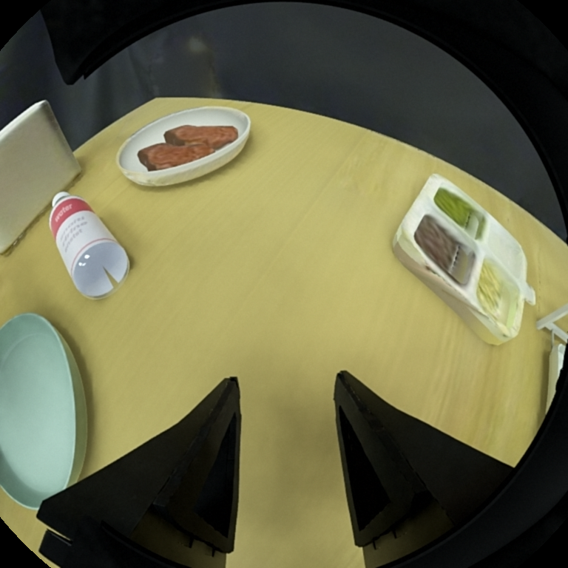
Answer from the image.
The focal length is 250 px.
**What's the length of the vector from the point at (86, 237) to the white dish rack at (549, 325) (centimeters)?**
~50.4 cm

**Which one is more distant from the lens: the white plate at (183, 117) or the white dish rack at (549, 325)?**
the white plate

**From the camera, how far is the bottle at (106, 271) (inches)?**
~7.4 in

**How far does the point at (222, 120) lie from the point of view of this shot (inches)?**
~14.3 in

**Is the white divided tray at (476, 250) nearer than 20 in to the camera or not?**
yes

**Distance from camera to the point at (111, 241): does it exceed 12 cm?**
yes

